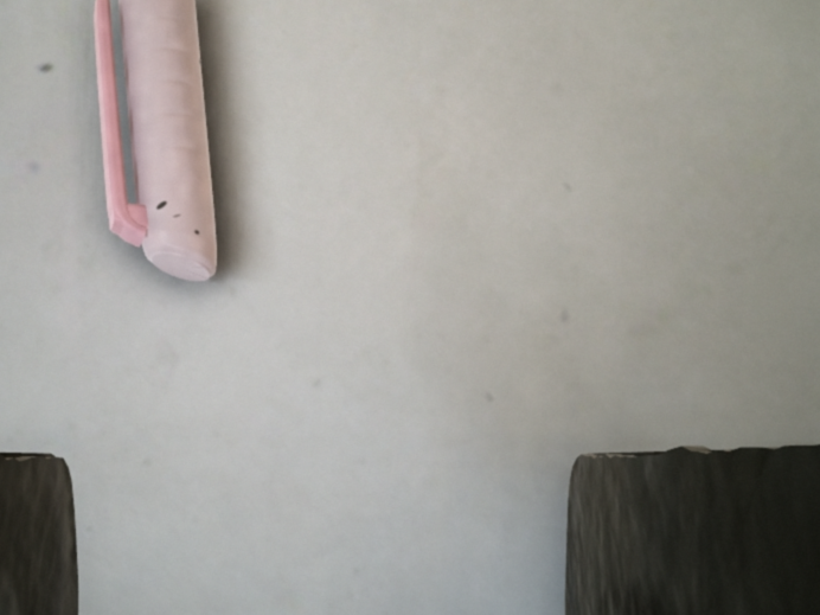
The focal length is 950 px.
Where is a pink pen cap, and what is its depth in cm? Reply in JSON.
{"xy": [168, 33], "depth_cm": 16.1}
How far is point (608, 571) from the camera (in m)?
0.07
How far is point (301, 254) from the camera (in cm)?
16.5
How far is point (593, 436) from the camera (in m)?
0.16
